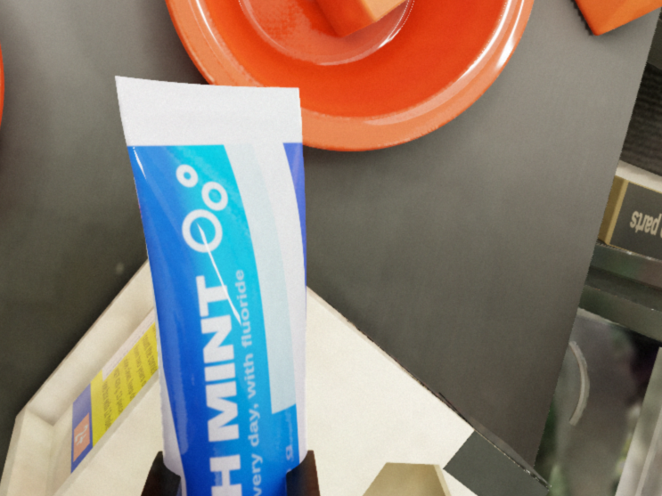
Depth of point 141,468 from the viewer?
22.9 cm
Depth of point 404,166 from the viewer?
39.3 cm
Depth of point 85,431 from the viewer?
30.0 cm
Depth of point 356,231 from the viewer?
39.1 cm
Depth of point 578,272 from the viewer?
44.2 cm
